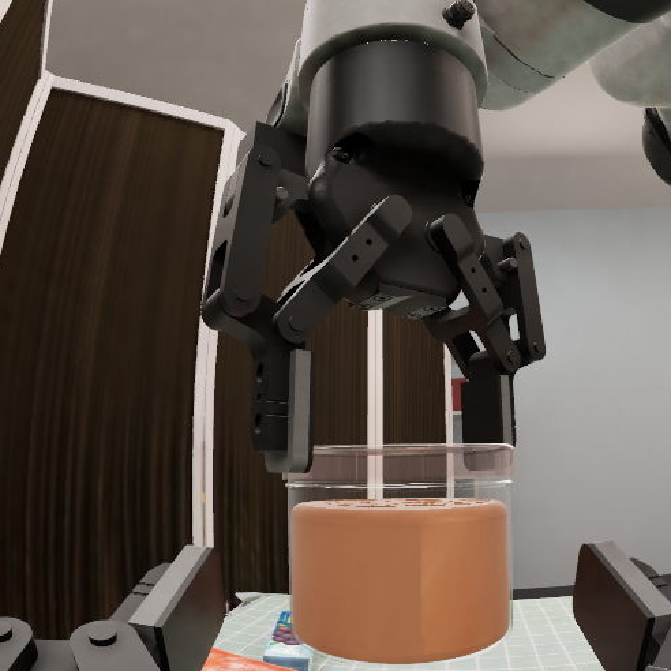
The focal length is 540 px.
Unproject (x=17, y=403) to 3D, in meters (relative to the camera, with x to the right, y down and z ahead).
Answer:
(-0.580, 0.128, 0.873)

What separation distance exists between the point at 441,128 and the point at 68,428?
931mm

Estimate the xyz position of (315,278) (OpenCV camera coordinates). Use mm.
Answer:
(-6, -18, 173)

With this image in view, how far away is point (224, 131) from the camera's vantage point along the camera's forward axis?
1192 millimetres

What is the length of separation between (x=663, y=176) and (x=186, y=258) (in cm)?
88.7

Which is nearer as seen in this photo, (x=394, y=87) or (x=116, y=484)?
(x=394, y=87)

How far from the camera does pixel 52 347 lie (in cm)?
92.5

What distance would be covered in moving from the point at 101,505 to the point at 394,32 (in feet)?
3.111

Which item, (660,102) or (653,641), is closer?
(653,641)

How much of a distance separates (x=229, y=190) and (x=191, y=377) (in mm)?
909

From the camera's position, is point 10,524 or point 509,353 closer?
point 509,353

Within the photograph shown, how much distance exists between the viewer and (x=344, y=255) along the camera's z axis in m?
0.175

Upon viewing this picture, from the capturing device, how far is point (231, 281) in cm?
15.9

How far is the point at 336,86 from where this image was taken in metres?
0.198

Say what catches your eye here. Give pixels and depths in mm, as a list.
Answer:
- brown jar (368,577): 146 mm

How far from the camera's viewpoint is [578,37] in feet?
0.782

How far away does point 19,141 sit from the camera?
3.068 ft

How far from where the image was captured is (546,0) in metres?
0.225
